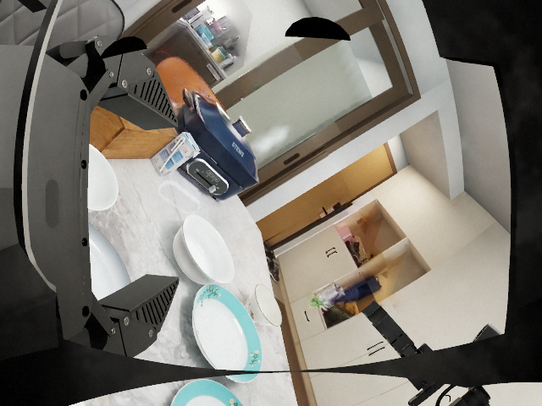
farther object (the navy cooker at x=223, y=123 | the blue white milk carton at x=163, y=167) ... the navy cooker
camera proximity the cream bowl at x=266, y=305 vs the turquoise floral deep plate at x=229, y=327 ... the turquoise floral deep plate
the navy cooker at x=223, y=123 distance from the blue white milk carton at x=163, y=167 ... 20.7 centimetres
